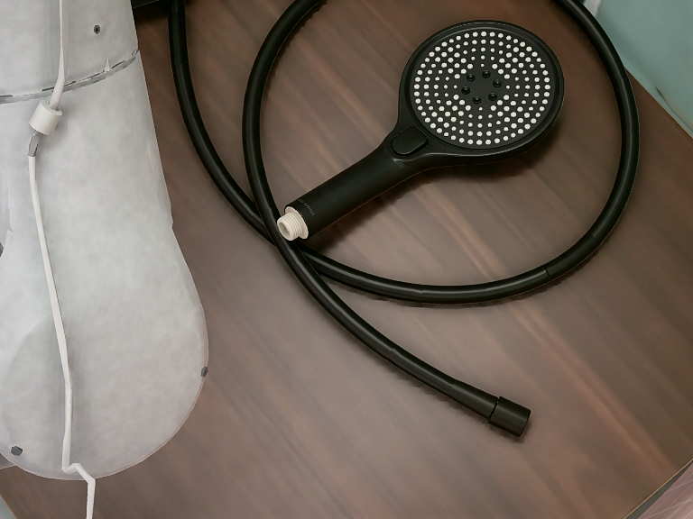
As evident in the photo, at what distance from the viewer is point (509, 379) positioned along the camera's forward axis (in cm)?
89.3

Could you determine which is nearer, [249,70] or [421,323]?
[421,323]

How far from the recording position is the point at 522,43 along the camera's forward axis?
0.951m

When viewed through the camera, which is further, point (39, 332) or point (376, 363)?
point (376, 363)

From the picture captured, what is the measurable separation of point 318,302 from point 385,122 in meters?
0.168

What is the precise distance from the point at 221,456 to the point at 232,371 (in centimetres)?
6.4

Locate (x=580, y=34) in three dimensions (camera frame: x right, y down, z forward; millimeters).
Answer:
(195, -187, 987)

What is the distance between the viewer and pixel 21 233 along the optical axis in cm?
45.6

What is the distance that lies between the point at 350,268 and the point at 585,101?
24.3cm

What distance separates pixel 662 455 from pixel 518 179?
24.0cm

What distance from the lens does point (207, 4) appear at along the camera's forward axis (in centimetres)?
98.9

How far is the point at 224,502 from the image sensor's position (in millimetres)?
860

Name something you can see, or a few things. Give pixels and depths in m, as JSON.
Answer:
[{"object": "hose connector", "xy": [515, 421], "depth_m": 0.861}, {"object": "black shower hose", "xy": [455, 388], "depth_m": 0.868}]

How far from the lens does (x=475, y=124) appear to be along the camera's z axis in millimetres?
924

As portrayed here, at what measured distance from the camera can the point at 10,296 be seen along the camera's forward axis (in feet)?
1.492

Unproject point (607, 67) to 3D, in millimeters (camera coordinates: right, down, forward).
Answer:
(212, -157, 966)

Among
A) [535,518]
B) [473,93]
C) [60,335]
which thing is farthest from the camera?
[473,93]

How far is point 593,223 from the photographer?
92.5 centimetres
